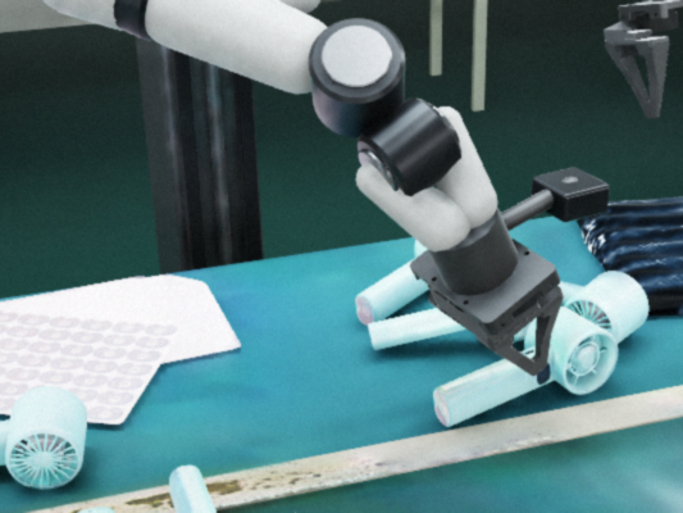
Query: Now find how far the handheld fan at 500,382 is from the light blue fan at 51,453.
Result: About 32.9 cm
Query: The handheld fan at 500,382 — depth?
Result: About 89.2 cm
Query: For this image, determine the depth of the white sticker sheet at 197,296.
Result: About 107.9 cm
Query: Measure the straight-line distance from the white sticker sheet at 197,296 to the spot at 336,55.
Result: About 36.9 cm
